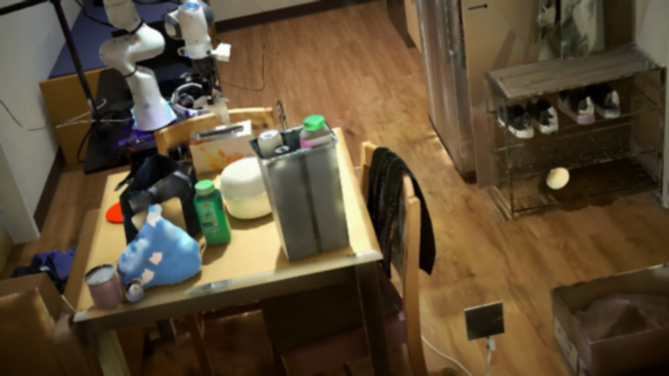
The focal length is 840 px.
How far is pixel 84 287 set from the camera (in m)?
2.540

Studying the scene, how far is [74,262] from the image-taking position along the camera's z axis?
111.66 inches

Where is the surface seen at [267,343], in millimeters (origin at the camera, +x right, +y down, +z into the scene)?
(-272, 627, 3398)

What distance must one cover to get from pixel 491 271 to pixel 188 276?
154.5 centimetres

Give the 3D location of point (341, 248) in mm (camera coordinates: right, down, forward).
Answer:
(20, 178, 2492)

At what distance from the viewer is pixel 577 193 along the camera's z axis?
3.967 metres

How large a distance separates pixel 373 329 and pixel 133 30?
5.053 ft

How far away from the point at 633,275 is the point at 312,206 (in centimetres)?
130.3

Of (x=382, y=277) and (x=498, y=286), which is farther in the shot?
(x=498, y=286)

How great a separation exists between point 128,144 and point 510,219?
1741 millimetres

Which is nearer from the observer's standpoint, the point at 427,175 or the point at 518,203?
the point at 518,203

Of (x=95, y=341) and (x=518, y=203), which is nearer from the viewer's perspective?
(x=95, y=341)

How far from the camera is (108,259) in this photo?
8.721ft

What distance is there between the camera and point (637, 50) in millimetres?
3783

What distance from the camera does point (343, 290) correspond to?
280.1cm

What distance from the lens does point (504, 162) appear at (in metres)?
4.106

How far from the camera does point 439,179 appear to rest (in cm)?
430.3
